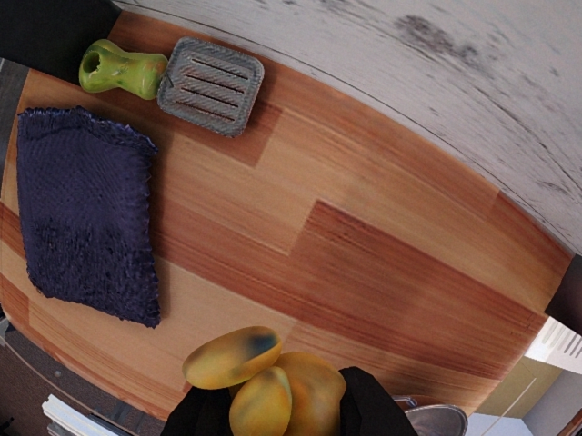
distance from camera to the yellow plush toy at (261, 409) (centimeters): 5.3
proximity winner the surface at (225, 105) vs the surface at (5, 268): surface at (225, 105)
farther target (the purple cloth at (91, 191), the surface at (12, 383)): surface at (12, 383)
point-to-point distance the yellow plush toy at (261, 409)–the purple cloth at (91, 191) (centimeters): 12.9
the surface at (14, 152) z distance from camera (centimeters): 12.0
